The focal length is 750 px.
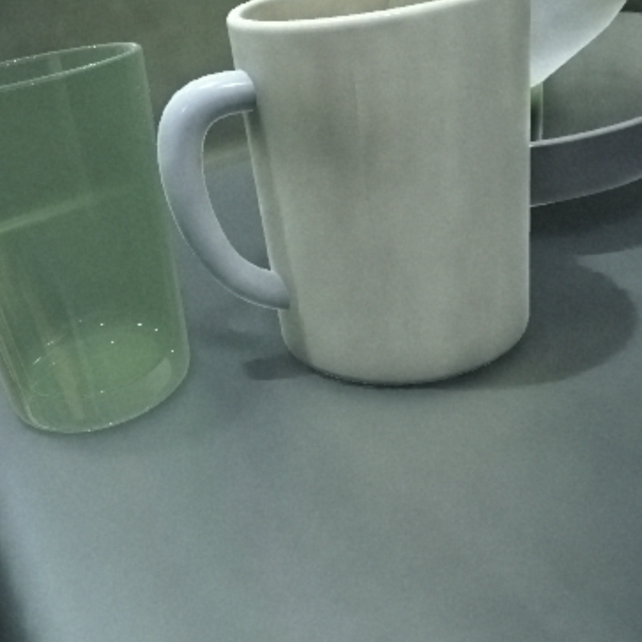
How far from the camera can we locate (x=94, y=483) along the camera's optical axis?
0.19 metres

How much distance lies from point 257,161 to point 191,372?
0.07m

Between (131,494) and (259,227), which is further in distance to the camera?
(259,227)

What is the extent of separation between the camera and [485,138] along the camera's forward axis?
186mm

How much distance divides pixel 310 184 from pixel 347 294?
3.2cm

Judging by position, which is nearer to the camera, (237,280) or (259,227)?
(237,280)

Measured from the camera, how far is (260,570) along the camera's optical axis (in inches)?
6.36

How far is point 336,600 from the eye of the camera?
0.15m

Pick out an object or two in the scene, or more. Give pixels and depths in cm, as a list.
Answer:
- mug (372, 262): 19.6 cm
- glass (13, 138): 16.3 cm

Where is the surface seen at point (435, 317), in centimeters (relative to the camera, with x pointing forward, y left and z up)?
(20.3, -2.9, 0.2)

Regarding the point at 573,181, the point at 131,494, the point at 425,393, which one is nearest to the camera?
the point at 131,494

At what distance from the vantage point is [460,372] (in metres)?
0.21

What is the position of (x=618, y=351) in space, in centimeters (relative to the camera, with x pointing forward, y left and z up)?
(21.8, -8.0, -0.7)

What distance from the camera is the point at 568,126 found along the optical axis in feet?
1.24

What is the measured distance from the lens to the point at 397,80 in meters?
0.17

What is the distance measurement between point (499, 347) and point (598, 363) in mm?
25

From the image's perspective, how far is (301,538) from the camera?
0.17m

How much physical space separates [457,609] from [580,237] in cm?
17.5
